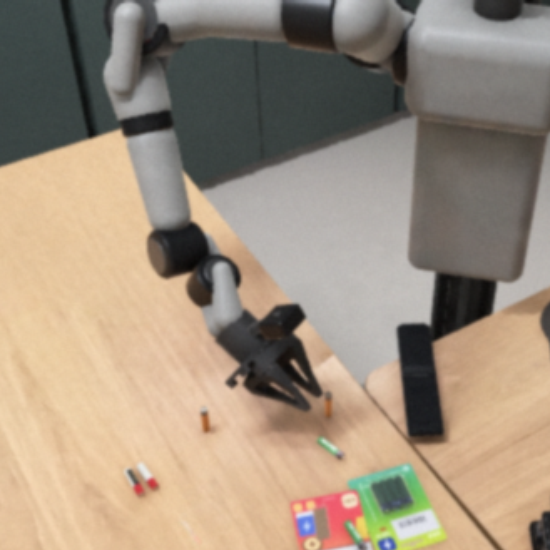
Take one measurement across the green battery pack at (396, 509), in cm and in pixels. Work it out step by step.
True size ≈ 8.7 cm
Edges: (366, 523), (427, 496)
Size in pixels = √((427 - 366)² + (523 - 496)²) = 67 px
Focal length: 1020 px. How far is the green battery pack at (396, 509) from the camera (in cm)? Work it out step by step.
Depth = focal length × true size / size in pixels = 1020 × 8.7 / 67 = 132.4 cm
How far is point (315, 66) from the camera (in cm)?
280.9
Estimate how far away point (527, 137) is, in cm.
129.6
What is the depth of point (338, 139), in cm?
307.8
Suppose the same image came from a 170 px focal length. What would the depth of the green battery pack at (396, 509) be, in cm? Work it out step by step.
Depth = focal length × true size / size in pixels = 170 × 8.7 / 67 = 22.1 cm
